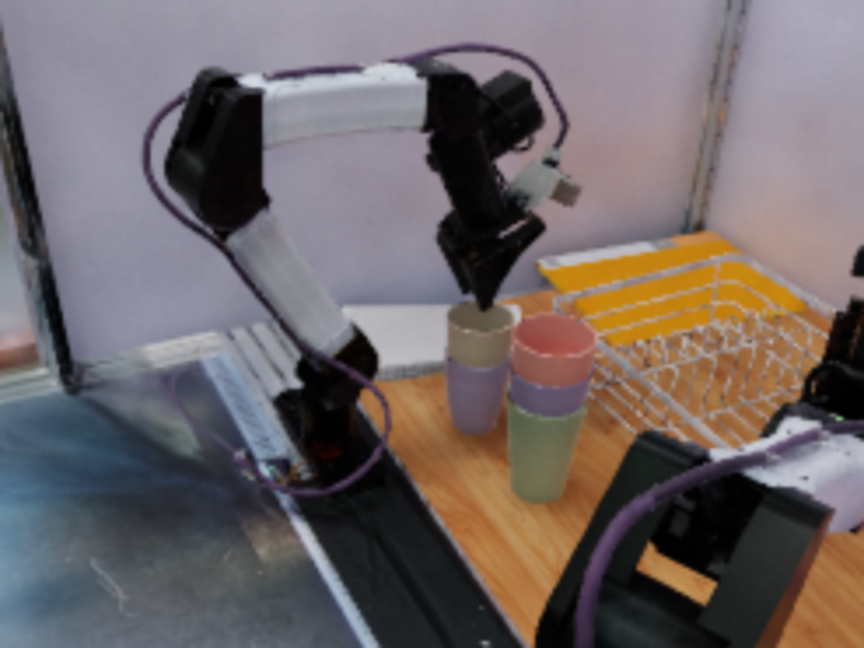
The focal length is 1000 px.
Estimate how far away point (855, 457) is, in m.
0.56
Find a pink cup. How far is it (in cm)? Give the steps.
Position in the image: (536, 359)
Opposite edges: (511, 352), (594, 352)
Apparent span = 594 - 511 = 83 px
True span ≈ 8.2 cm
Depth = focal length × true span / apparent span = 1000 × 8.2 / 83 = 98.8 cm
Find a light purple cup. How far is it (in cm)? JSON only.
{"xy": [463, 404], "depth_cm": 117.8}
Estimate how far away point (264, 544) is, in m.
1.05
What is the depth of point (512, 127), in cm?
104.8
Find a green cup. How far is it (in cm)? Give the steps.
Position in the image: (550, 460)
Opposite edges: (507, 442), (573, 454)
Apparent span = √((573 - 507)² + (454 - 442)²) = 67 px
True span ≈ 7.1 cm
Depth = focal length × true span / apparent span = 1000 × 7.1 / 67 = 106.0 cm
